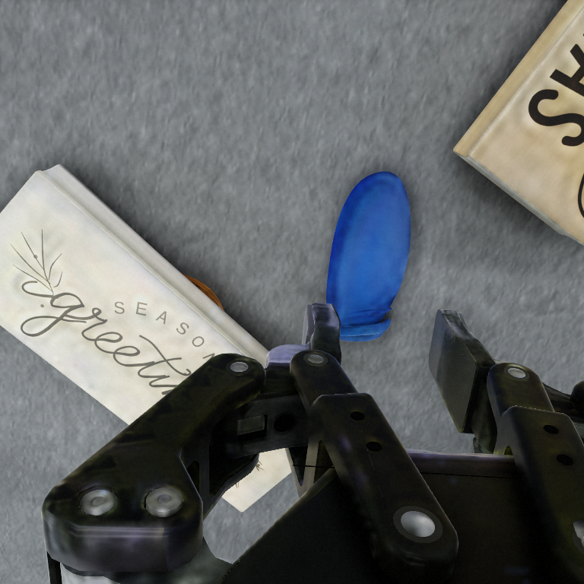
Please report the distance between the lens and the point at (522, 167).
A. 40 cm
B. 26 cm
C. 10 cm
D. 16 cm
D.

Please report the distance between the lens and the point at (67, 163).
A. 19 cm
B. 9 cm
A.

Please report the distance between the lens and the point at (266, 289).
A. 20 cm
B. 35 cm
A.

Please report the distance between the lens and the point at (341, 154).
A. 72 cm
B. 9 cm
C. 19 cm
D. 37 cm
C.

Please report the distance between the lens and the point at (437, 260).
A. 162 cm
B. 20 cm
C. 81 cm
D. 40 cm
B.

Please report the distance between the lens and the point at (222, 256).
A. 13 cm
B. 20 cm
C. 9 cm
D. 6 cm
B.

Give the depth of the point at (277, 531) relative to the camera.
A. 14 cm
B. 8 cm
B.

